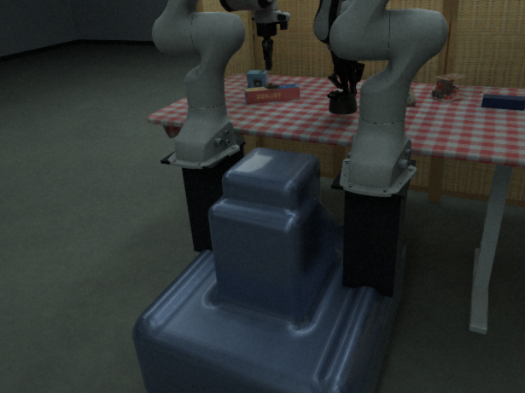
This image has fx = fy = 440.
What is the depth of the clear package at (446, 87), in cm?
156.6
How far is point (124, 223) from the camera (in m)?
2.344
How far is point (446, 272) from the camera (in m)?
1.839
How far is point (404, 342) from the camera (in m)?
1.523
